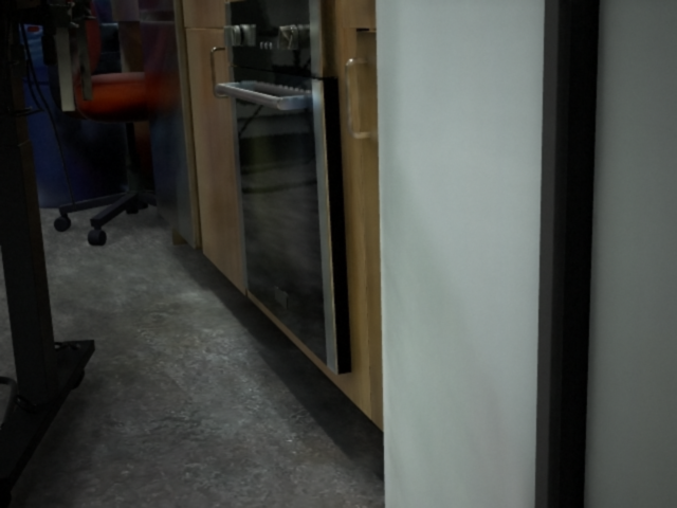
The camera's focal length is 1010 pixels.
* **distance between the oven knob @ (286, 39) and the oven door @ (287, 275) (centimeters):** 43
* **sensor-to-oven knob @ (286, 39) distance (centimeters):** 157
* **point (423, 185) ↔ point (379, 379) distance (centimeters):** 73
* **direct distance point (305, 94)–point (552, 186) (centimeters):** 101
* **point (379, 379) depth (centimeters):** 148
* **point (305, 94) camera depth (centimeters):** 157
* **the oven door @ (287, 275) distance from viewpoint (centimeters):** 180
* **point (199, 240) depth (centimeters):** 265
